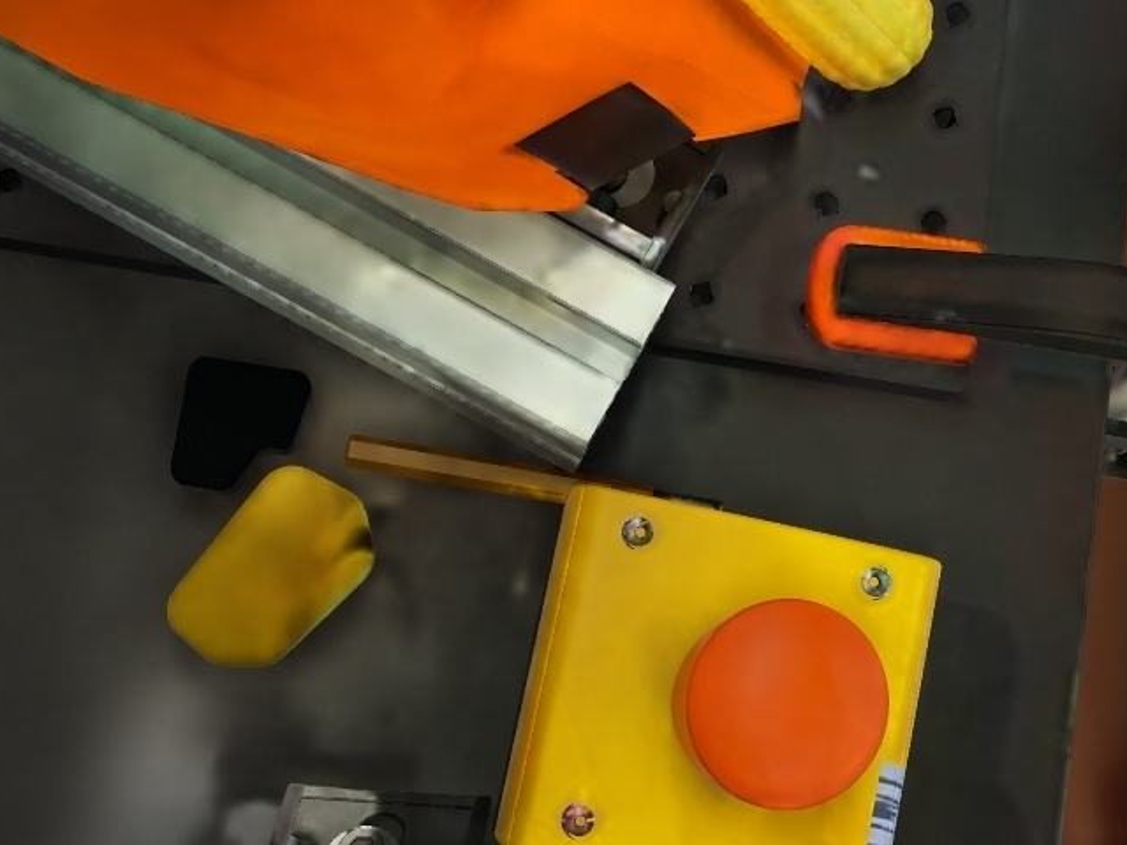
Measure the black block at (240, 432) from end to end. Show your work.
True size ≈ 2.9 cm
Endpoints: (229, 494), (254, 363)
Apparent size = √((254 − 229)² + (494 − 363)²) = 133 px
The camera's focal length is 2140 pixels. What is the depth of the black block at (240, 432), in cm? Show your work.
Distance = focal length × true size ÷ apparent size = 2140 × 2.9 ÷ 133 = 46.7 cm
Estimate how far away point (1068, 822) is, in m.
1.176
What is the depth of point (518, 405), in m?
0.427
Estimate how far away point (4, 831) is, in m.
0.449
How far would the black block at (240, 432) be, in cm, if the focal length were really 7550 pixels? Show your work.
Distance = focal length × true size ÷ apparent size = 7550 × 2.9 ÷ 133 = 164.6 cm
